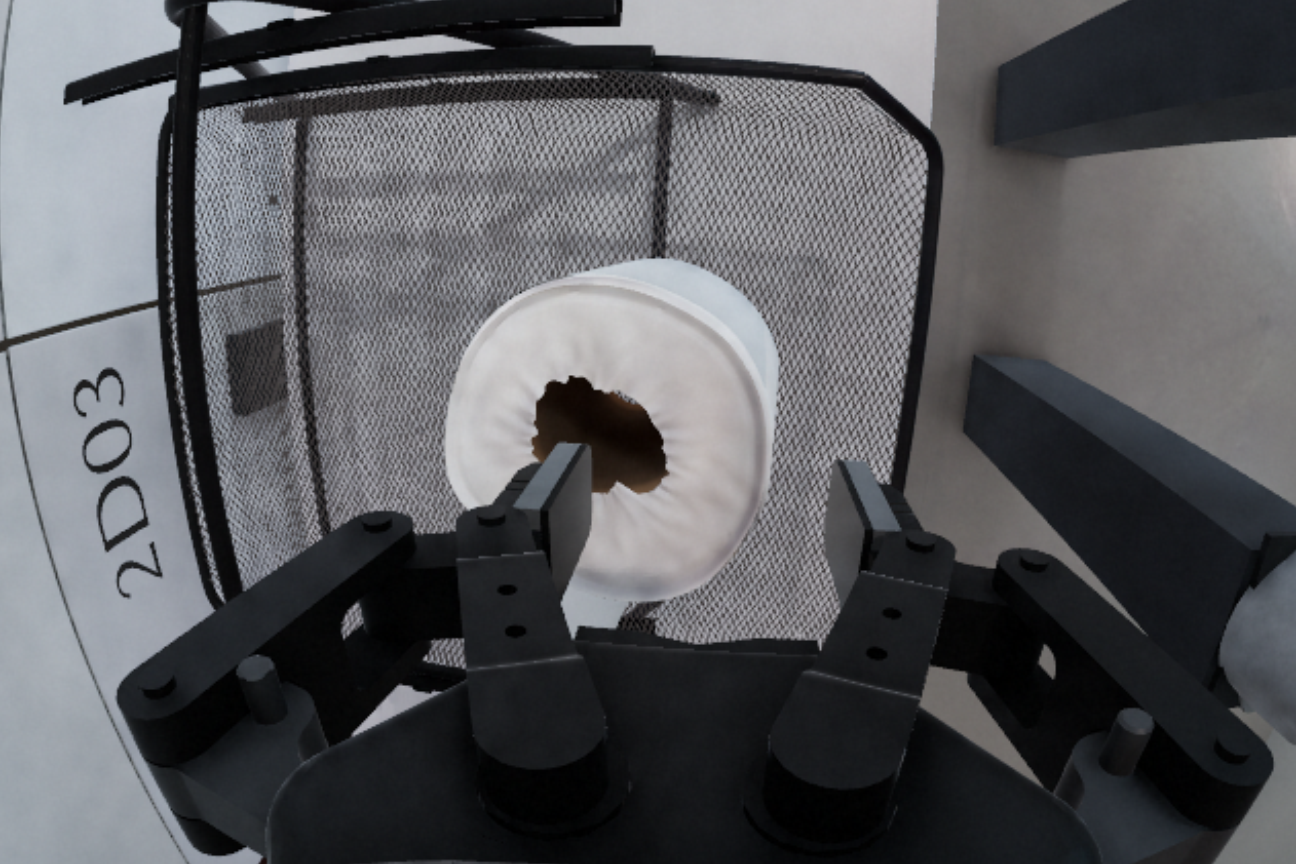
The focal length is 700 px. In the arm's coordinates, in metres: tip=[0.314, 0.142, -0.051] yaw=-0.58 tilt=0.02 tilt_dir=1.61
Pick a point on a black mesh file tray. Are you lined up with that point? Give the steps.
Black mesh file tray: at (927, 259)
Going straight down, the gripper lands at: (715, 444)
Offset right in the picture ≈ 0.079 m
Offset up in the picture ≈ 0.048 m
Picture right, in the arm's axes = (cos(yaw), sin(yaw)) = (cos(-0.58), sin(-0.58)) = (0.836, -0.548)
Picture up, in the arm's axes = (-sin(yaw), cos(yaw)) = (0.548, 0.836)
Move = offset right × picture right + offset up × picture up = 0.079 × (0.836, -0.548) + 0.048 × (0.548, 0.836) = (0.092, -0.003) m
Goal = tip + move = (0.314, 0.142) + (0.092, -0.003) = (0.406, 0.139) m
Distance to move = √(0.092² + (-0.003)²) = 0.092 m
Lined up (within 0.02 m)? 0.092 ≥ 0.02, so no
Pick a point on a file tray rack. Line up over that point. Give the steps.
File tray rack: at (413, 17)
Going straight down, the gripper lands at: (715, 444)
Offset right in the picture ≈ -0.090 m
Offset up in the picture ≈ 0.115 m
Picture right, in the arm's axes = (cos(yaw), sin(yaw)) = (cos(-0.58), sin(-0.58)) = (0.836, -0.548)
Picture up, in the arm's axes = (-sin(yaw), cos(yaw)) = (0.548, 0.836)
Move = offset right × picture right + offset up × picture up = -0.090 × (0.836, -0.548) + 0.115 × (0.548, 0.836) = (-0.012, 0.145) m
Goal = tip + move = (0.314, 0.142) + (-0.012, 0.145) = (0.302, 0.287) m
Distance to move = √((-0.012)² + 0.145²) = 0.145 m
Lined up before moving (within 0.02 m)? 0.145 ≥ 0.02, so no
